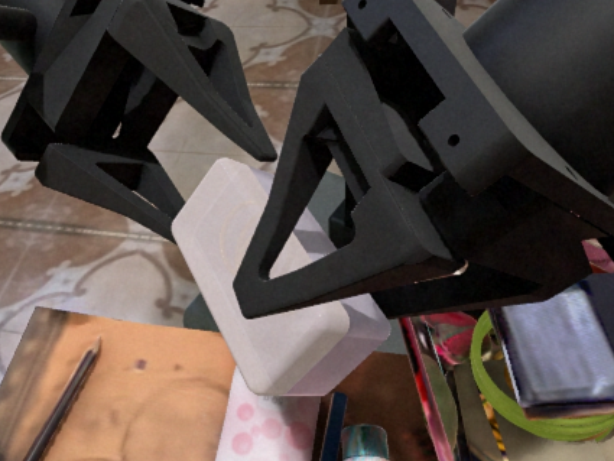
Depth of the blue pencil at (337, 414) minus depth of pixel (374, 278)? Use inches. 5.7in behind.
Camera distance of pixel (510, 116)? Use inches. I'd estimate 5.0in.
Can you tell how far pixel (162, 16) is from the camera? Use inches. Its depth is about 8.8in.
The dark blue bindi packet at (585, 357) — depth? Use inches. 10.9in from the camera.
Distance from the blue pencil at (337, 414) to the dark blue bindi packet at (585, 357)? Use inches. Just about 4.4in.
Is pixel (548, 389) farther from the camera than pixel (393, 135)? Yes.
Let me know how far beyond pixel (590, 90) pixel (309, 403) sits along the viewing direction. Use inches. 6.0in, approximately.
